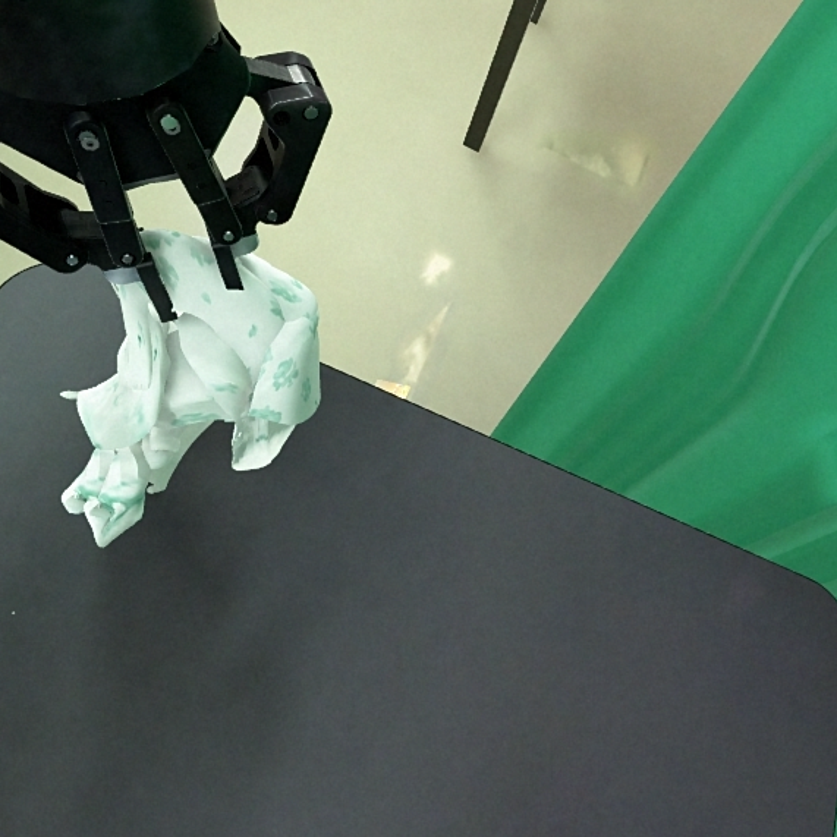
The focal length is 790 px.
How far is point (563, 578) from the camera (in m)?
0.592
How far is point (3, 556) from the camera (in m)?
0.482
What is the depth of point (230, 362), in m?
0.360
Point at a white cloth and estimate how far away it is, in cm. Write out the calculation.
Location: (183, 365)
Endpoints: (129, 527), (256, 256)
Size in the image = sqrt((256 - 129)**2 + (527 - 256)**2) = 299 px
Actual size ~ 14.4 cm
Depth = focal length * actual size / size in the image = 790 * 14.4 / 299 = 38.0 cm
